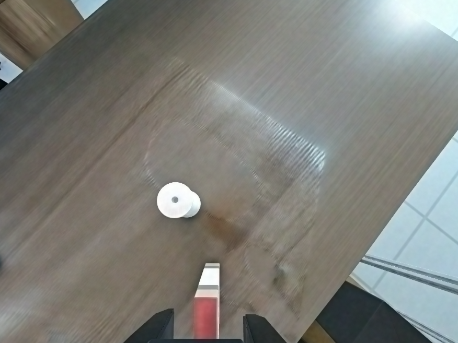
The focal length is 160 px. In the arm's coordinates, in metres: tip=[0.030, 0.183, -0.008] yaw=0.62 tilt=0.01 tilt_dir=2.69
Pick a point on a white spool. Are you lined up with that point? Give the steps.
White spool: pixel (174, 194)
Going straight down, the gripper lands at: (214, 285)
Gap right in the picture ~ -0.032 m
Gap up in the picture ~ 0.089 m
Picture right, in the arm's axes = (cos(yaw), sin(yaw)) = (cos(0.62), sin(0.62)) = (0.814, 0.581)
Picture up, in the arm's axes = (-sin(yaw), cos(yaw)) = (-0.581, 0.814)
Move = gap right * picture right + gap up * picture up = -0.032 * (0.814, 0.581) + 0.089 * (-0.581, 0.814) = (-0.078, 0.054) m
Target = tip + move = (0.030, 0.183) + (-0.078, 0.054) = (-0.048, 0.237) m
Distance to move = sqrt((-0.078)**2 + 0.054**2) = 0.095 m
Lined up (within 0.02 m)? 0.095 >= 0.02, so no
